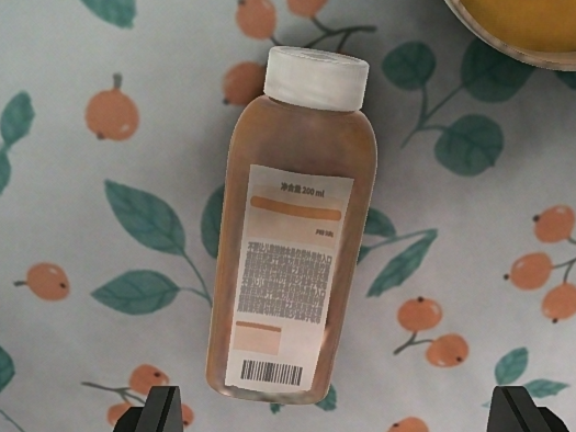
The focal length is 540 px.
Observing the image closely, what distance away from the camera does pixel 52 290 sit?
28.5 centimetres

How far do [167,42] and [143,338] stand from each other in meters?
0.156

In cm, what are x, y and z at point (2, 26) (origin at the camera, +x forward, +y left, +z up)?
(23.6, 12.3, 8.2)

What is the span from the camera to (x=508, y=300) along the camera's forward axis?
286 mm

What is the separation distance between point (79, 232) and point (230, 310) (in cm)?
9.0

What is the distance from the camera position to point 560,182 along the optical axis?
10.28 inches

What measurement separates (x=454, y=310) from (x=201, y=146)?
0.158 m

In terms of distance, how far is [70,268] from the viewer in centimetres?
28.0

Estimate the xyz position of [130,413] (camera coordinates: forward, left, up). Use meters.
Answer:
(0.140, 0.041, -0.051)

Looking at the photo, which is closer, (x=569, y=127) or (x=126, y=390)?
(x=569, y=127)

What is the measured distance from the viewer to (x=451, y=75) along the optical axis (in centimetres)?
24.2

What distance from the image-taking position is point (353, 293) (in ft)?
0.935

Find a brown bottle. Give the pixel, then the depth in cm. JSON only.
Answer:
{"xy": [289, 349], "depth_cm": 25.1}

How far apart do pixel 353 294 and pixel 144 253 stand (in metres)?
0.110

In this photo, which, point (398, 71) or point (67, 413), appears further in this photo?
point (67, 413)

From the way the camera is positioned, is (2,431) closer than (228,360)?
No

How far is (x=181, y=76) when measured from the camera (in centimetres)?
24.3

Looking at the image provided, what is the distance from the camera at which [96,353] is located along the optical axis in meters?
0.301
